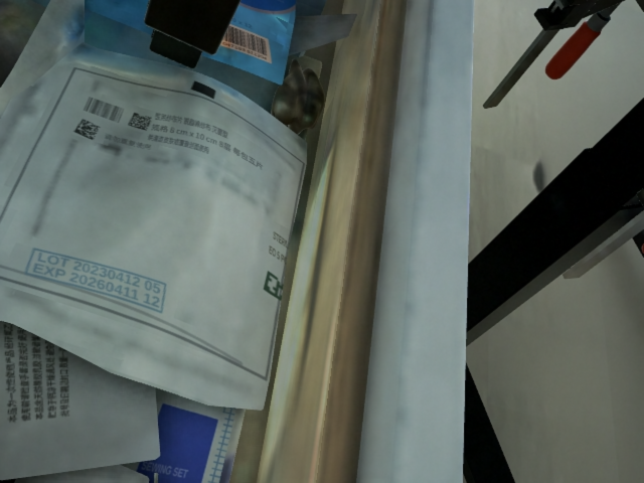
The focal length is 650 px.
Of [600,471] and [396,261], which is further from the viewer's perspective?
[600,471]

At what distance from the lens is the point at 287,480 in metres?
0.22

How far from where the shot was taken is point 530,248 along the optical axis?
810 mm

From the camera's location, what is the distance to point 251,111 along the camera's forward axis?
0.940ft

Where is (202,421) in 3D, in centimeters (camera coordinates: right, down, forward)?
(-4.5, 6.7, 24.3)

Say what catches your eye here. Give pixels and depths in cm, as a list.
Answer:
- white packet (145, 163): 25.0 cm

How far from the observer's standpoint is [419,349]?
0.19 m

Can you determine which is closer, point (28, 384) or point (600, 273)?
point (28, 384)

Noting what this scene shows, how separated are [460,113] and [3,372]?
7.23 inches

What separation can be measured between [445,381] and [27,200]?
0.15m

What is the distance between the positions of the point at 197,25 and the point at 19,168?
0.08 metres

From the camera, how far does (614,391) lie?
48.47 inches

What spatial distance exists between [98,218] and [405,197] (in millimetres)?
109

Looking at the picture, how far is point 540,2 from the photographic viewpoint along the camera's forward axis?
1.78 m

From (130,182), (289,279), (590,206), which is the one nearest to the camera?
(130,182)

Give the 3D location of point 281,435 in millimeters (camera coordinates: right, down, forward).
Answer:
(-16, 75, 249)

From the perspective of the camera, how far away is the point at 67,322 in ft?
0.69

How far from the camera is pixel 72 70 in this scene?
0.26m
